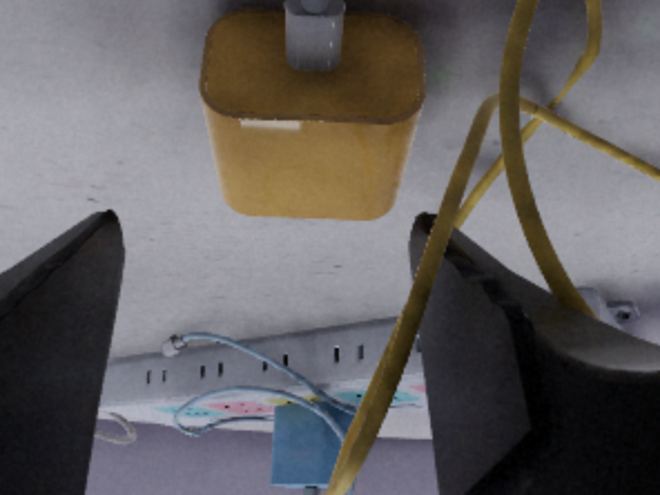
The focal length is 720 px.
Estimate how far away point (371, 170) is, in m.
0.142
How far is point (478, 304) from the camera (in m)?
0.100
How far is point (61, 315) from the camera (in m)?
0.113
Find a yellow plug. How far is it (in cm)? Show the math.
Position in the image: (348, 132)
Edge pixels: (198, 84), (425, 93)
Apparent span = sqrt((425 - 198)**2 + (93 - 84)**2) = 227 px
Physical span ~ 4.2 cm
Depth = focal length * physical span / apparent span = 720 * 4.2 / 227 = 13.3 cm
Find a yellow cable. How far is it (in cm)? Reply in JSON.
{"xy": [382, 384], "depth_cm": 11.2}
